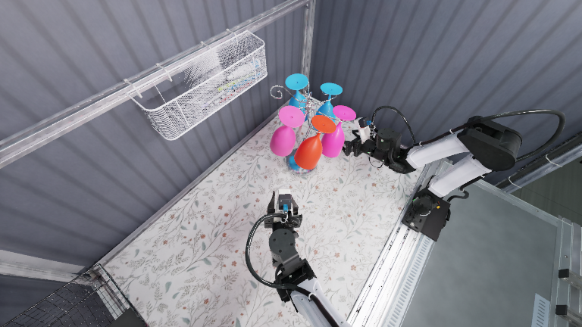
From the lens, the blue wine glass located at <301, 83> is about 0.73 m away.
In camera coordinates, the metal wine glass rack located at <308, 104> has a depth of 0.69 m.
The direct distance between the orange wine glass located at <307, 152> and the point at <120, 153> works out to 0.53 m.
